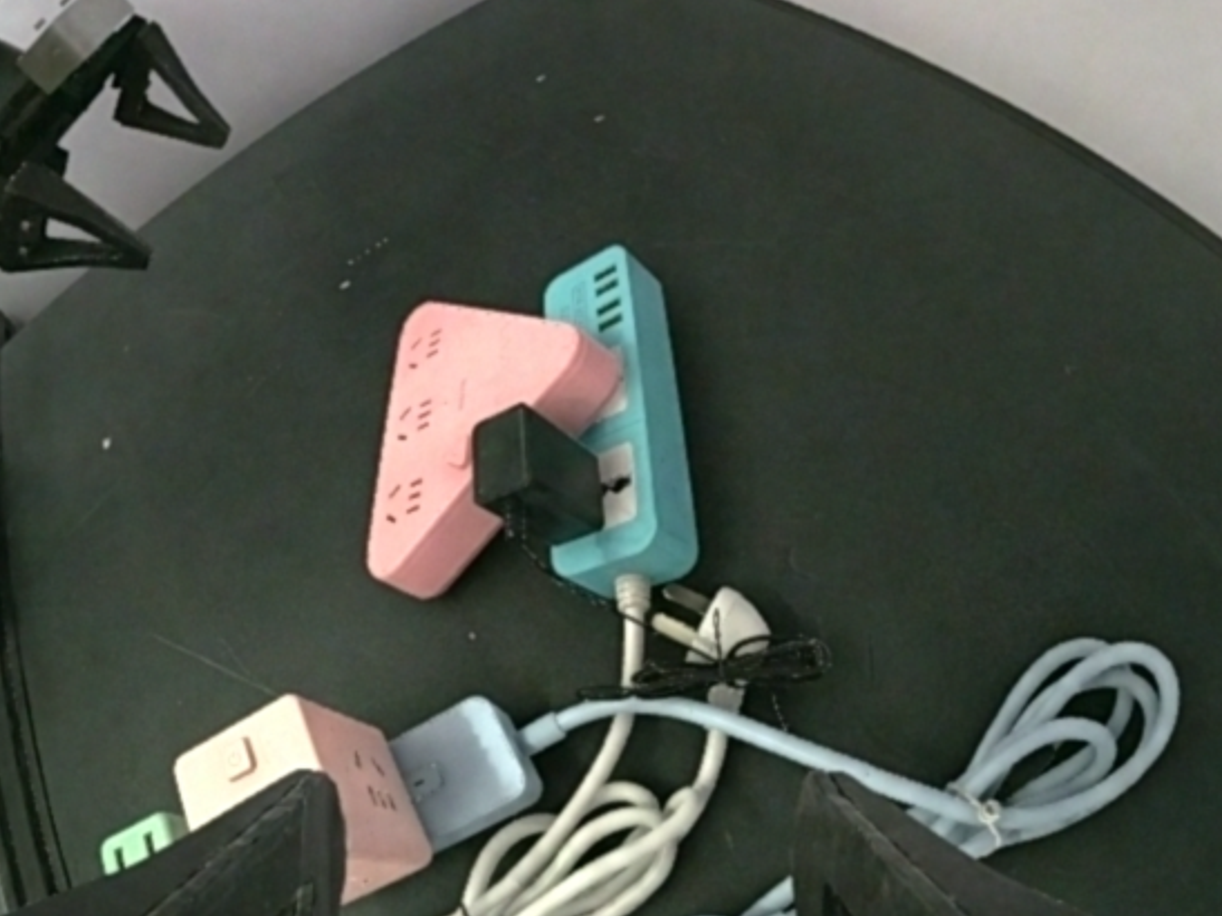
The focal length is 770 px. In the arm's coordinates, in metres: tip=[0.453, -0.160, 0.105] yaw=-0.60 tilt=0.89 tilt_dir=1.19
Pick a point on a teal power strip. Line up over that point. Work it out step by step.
Teal power strip: at (631, 548)
Going straight down, the gripper lands at: (705, 855)
Offset right in the image ≈ -0.019 m
Offset up in the image ≈ 0.109 m
Image right, in the arm's axes = (cos(yaw), sin(yaw)) = (cos(-0.60), sin(-0.60)) = (0.825, -0.565)
Image up, in the arm's axes = (-sin(yaw), cos(yaw)) = (0.565, 0.825)
Move = offset right * image right + offset up * image up = -0.019 * (0.825, -0.565) + 0.109 * (0.565, 0.825) = (0.046, 0.101) m
Goal = tip + move = (0.453, -0.160) + (0.046, 0.101) = (0.499, -0.059) m
Distance to move = sqrt(0.046^2 + 0.101^2) = 0.111 m
Lined up already (within 0.02 m)? 0.111 >= 0.02, so no
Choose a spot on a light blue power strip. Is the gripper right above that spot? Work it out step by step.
Light blue power strip: at (481, 780)
Going straight down, the gripper lands at: (705, 855)
Offset right in the image ≈ -0.078 m
Offset up in the image ≈ 0.028 m
Image right, in the arm's axes = (cos(yaw), sin(yaw)) = (cos(-0.60), sin(-0.60)) = (0.825, -0.565)
Image up, in the arm's axes = (-sin(yaw), cos(yaw)) = (0.565, 0.825)
Move = offset right * image right + offset up * image up = -0.078 * (0.825, -0.565) + 0.028 * (0.565, 0.825) = (-0.049, 0.067) m
Goal = tip + move = (0.453, -0.160) + (-0.049, 0.067) = (0.404, -0.093) m
Distance to move = sqrt((-0.049)^2 + 0.067^2) = 0.083 m
Lined up (within 0.02 m)? 0.083 >= 0.02, so no
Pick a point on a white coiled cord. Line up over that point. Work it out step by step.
White coiled cord: at (599, 765)
Going straight down, the gripper lands at: (705, 855)
Offset right in the image ≈ -0.035 m
Offset up in the image ≈ 0.034 m
Image right, in the arm's axes = (cos(yaw), sin(yaw)) = (cos(-0.60), sin(-0.60)) = (0.825, -0.565)
Image up, in the arm's axes = (-sin(yaw), cos(yaw)) = (0.565, 0.825)
Move = offset right * image right + offset up * image up = -0.035 * (0.825, -0.565) + 0.034 * (0.565, 0.825) = (-0.010, 0.048) m
Goal = tip + move = (0.453, -0.160) + (-0.010, 0.048) = (0.443, -0.112) m
Distance to move = sqrt((-0.010)^2 + 0.048^2) = 0.049 m
Lined up already (within 0.02 m)? 0.049 >= 0.02, so no
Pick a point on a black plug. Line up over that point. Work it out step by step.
Black plug: at (512, 472)
Going straight down, the gripper lands at: (705, 855)
Offset right in the image ≈ -0.052 m
Offset up in the image ≈ 0.124 m
Image right, in the arm's axes = (cos(yaw), sin(yaw)) = (cos(-0.60), sin(-0.60)) = (0.825, -0.565)
Image up, in the arm's axes = (-sin(yaw), cos(yaw)) = (0.565, 0.825)
Move = offset right * image right + offset up * image up = -0.052 * (0.825, -0.565) + 0.124 * (0.565, 0.825) = (0.027, 0.132) m
Goal = tip + move = (0.453, -0.160) + (0.027, 0.132) = (0.480, -0.028) m
Distance to move = sqrt(0.027^2 + 0.132^2) = 0.135 m
Lined up already (within 0.02 m)? 0.135 >= 0.02, so no
